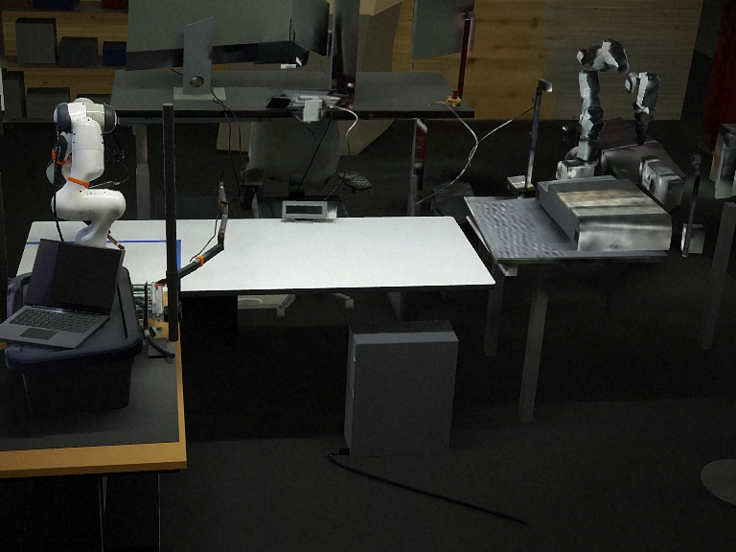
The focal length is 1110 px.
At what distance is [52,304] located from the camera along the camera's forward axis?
3.551 meters

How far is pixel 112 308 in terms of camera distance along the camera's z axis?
11.771 ft

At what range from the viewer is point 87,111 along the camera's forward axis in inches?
156.71

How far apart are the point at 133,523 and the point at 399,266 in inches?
59.63

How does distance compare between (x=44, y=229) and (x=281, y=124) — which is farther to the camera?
(x=281, y=124)

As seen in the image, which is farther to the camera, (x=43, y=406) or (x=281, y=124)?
(x=281, y=124)

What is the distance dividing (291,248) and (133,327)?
1.362 m

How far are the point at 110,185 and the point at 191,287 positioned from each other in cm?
54.7

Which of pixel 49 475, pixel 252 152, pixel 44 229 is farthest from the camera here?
pixel 252 152

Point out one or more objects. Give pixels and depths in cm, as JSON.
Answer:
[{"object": "tub lid", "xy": [124, 341], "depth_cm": 332.7}, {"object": "laptop", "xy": [61, 266], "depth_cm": 358.0}]

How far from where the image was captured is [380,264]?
15.006ft

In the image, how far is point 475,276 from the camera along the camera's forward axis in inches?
177.68

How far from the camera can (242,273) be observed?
174.20 inches

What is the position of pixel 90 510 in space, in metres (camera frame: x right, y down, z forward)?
(-0.822, 0.695, 3.289)

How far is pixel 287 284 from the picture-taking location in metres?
4.353

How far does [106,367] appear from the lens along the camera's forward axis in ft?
10.884

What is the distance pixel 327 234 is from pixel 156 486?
4.684 ft

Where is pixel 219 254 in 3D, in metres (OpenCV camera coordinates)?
(-0.613, -0.089, 4.592)
